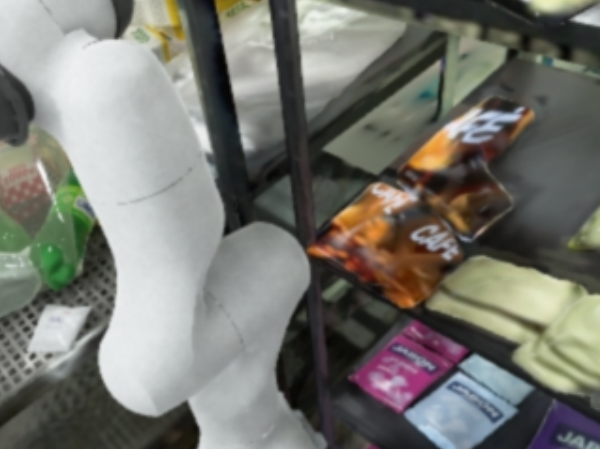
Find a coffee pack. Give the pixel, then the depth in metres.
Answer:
[474,196], 0.961 metres

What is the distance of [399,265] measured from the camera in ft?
2.938

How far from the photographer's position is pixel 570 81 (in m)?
1.156

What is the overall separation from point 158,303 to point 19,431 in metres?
1.156

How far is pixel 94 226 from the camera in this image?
1310 mm

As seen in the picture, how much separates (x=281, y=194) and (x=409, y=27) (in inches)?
21.54

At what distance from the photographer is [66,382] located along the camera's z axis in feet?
5.110

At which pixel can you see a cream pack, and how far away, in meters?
(520, 290), 0.830 meters

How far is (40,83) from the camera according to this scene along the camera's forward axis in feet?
1.525

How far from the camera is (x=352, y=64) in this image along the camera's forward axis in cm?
127.2

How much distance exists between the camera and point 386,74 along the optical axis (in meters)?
1.281

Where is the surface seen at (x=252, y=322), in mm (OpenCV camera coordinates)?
(-50, 99, 636)

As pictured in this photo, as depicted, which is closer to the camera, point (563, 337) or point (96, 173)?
point (96, 173)

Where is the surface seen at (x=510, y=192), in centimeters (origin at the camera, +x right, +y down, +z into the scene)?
(28.7, -4.1, 98.9)

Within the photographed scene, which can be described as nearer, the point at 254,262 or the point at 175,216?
the point at 175,216

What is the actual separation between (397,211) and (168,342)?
0.463 m

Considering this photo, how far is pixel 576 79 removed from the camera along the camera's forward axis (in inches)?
45.56

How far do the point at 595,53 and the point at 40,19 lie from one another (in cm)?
40.7
